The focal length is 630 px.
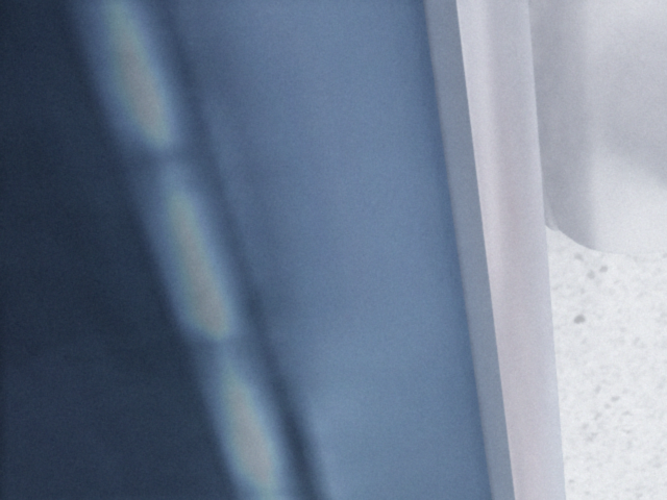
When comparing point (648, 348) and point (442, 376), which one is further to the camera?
point (648, 348)

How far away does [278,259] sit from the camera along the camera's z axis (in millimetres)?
320

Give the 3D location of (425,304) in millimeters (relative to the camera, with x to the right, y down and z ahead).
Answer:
(48, 28, 326)

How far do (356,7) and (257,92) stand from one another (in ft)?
0.19

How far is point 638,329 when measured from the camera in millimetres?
1014

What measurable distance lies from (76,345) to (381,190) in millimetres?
189

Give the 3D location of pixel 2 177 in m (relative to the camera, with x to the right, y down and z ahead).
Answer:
(-0.162, -0.036, 0.310)

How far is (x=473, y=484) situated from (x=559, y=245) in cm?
65.9

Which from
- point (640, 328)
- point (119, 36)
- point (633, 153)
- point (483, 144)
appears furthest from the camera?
point (640, 328)

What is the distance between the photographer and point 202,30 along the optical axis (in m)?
0.28

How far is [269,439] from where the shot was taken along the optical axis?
1.207 ft

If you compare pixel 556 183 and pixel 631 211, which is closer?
pixel 631 211

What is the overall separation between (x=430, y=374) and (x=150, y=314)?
155 millimetres

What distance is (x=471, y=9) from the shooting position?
15.9cm

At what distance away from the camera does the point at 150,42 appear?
28.0 cm

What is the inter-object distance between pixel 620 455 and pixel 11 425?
3.462 ft

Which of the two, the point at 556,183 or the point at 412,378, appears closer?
the point at 412,378

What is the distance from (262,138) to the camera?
29.5 centimetres

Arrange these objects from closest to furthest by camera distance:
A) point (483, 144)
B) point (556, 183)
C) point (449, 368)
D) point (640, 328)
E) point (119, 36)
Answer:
point (483, 144) < point (119, 36) < point (449, 368) < point (556, 183) < point (640, 328)

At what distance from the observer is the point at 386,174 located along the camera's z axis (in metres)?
0.30

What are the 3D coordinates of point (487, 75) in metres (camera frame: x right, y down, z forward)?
(0.040, -0.046, 0.165)

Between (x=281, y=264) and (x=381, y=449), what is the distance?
0.13 m

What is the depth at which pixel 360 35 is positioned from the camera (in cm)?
27.4
